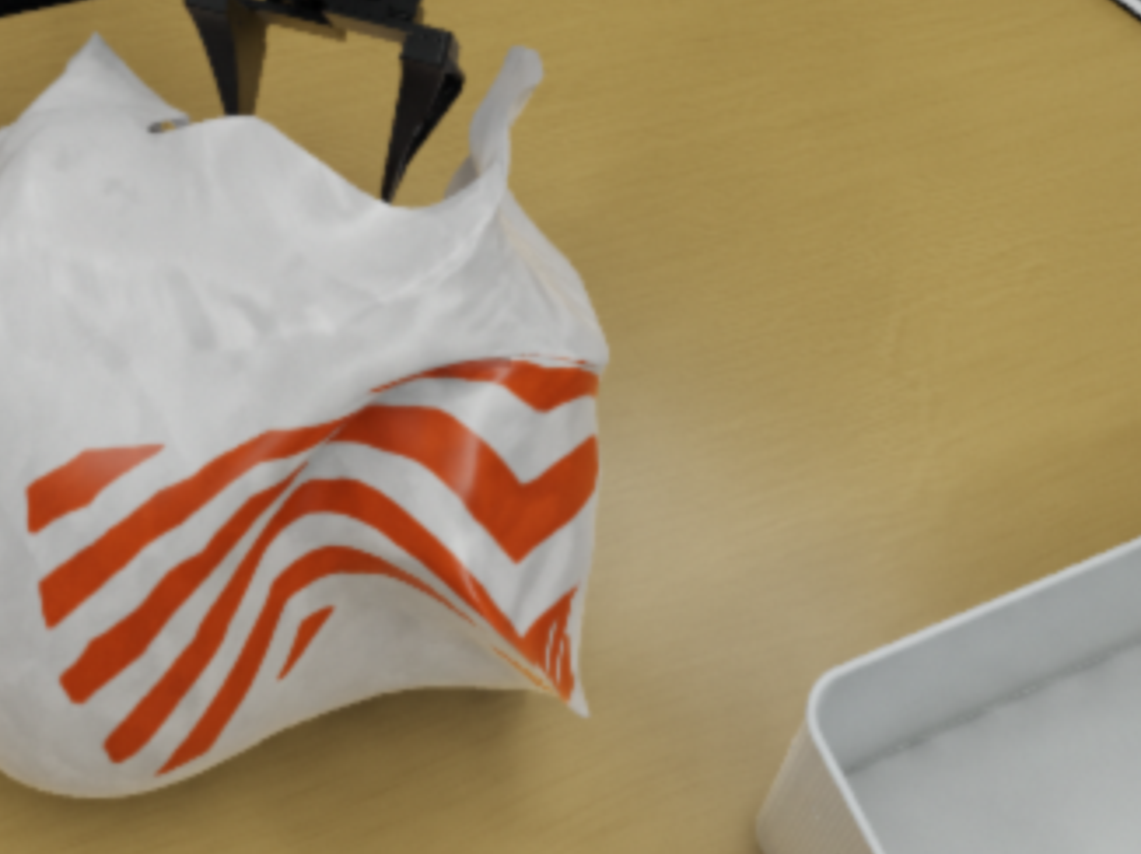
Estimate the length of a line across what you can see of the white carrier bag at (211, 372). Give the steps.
Actual size ≈ 29.4 cm
Edge pixels: (199, 773), (220, 119)
Apparent size = √((220 − 199)² + (773 − 119)²) = 654 px
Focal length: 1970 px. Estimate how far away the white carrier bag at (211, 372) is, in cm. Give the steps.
Depth = focal length × actual size / apparent size = 1970 × 29.4 / 654 = 88.6 cm
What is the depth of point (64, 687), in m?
0.845
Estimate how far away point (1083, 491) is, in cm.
110.7
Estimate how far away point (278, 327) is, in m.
0.825
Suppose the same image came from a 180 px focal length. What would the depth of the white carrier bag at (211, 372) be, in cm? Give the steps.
Depth = focal length × actual size / apparent size = 180 × 29.4 / 654 = 8.1 cm
